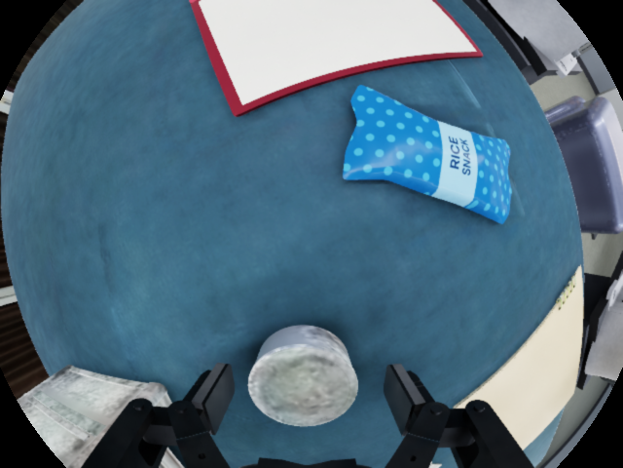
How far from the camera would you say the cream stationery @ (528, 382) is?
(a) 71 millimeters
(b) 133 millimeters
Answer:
b
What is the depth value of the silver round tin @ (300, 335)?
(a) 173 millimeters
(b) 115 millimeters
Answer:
b
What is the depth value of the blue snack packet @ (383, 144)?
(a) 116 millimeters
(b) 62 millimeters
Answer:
a
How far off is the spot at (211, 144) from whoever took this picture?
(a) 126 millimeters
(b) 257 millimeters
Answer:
a
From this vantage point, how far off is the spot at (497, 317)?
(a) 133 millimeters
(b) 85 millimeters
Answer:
a
